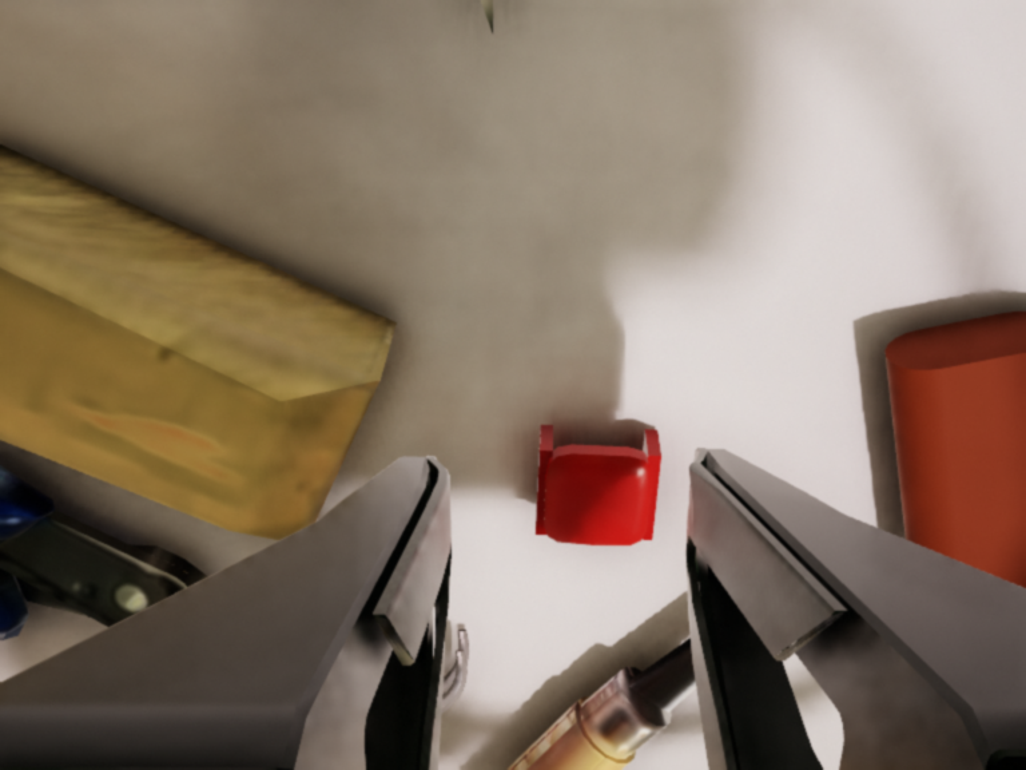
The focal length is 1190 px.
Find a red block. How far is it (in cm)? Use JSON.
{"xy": [604, 500], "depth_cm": 16.3}
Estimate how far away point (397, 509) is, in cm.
11.2
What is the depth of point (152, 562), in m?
0.18
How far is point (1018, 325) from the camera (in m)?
0.15
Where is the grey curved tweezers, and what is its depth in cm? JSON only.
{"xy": [452, 679], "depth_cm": 18.9}
